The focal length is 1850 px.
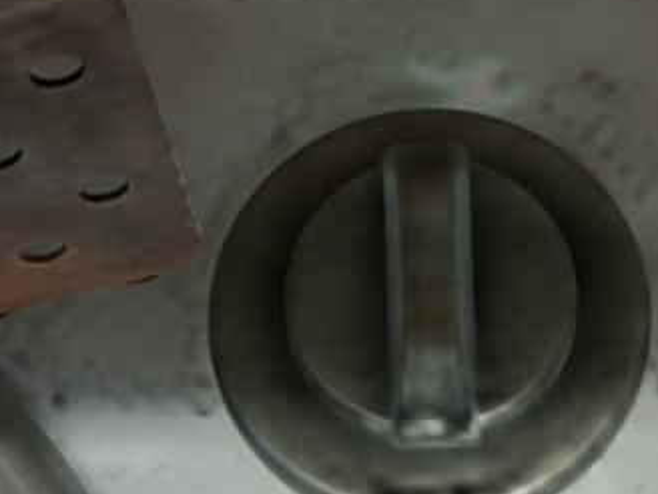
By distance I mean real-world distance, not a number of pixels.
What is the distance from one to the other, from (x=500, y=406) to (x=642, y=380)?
0.072 ft

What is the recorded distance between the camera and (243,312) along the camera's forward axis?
0.224m

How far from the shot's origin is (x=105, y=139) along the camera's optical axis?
0.501ft

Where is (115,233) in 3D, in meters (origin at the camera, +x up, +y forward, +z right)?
(0.001, 0.166, -0.019)

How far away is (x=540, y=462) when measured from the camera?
21.6 centimetres

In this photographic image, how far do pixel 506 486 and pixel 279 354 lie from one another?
0.032m

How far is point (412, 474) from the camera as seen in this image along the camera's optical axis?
21.7cm

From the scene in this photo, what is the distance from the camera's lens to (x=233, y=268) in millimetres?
226

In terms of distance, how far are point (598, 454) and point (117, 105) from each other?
0.092 meters

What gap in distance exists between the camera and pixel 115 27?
140 millimetres

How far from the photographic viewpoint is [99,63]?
0.144 meters

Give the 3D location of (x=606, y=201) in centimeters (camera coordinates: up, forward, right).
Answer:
(0.6, 22.6, 3.4)

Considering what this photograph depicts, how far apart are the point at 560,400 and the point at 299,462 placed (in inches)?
1.25

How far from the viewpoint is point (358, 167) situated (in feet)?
0.751

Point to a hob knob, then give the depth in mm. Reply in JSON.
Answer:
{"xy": [422, 292], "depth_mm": 207}
